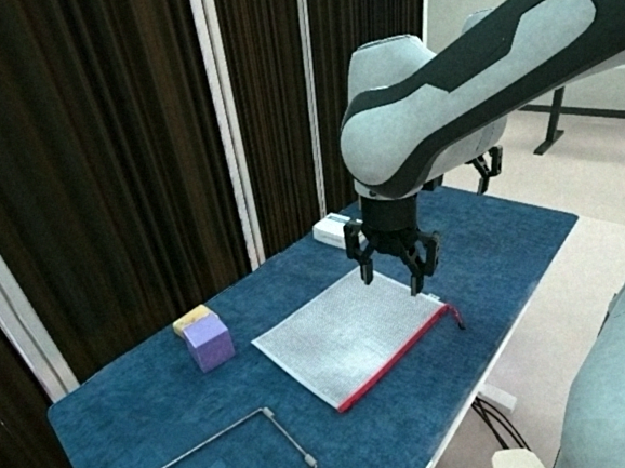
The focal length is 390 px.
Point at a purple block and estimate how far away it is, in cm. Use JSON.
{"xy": [213, 345], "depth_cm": 75.7}
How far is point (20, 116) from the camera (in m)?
0.68
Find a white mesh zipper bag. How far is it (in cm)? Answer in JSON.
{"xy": [342, 345], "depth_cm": 78.4}
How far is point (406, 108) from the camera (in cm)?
29.9
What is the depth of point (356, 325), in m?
0.83
